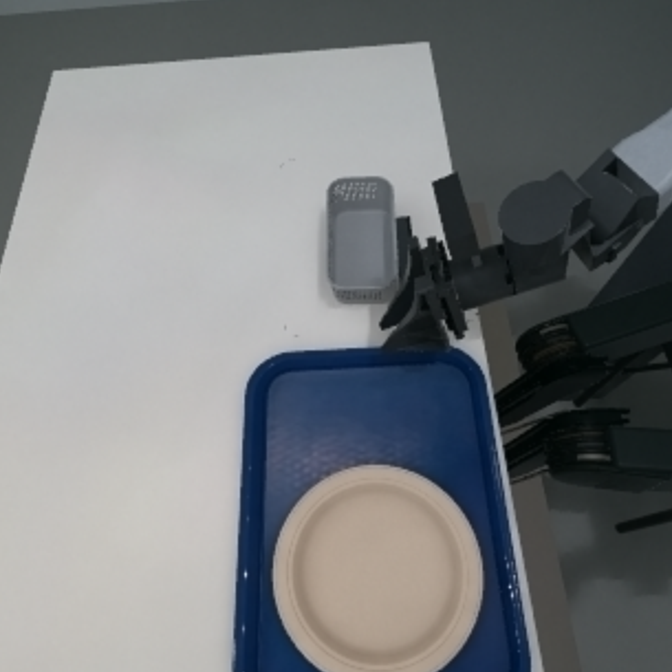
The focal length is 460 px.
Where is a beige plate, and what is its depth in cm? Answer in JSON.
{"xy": [393, 547], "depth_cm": 52.2}
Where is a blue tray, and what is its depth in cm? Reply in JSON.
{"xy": [302, 437], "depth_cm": 57.8}
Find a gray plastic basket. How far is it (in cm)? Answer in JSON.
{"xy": [351, 236], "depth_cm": 69.1}
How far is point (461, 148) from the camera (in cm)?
175.3
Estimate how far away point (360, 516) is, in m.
0.536
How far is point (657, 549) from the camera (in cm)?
120.9
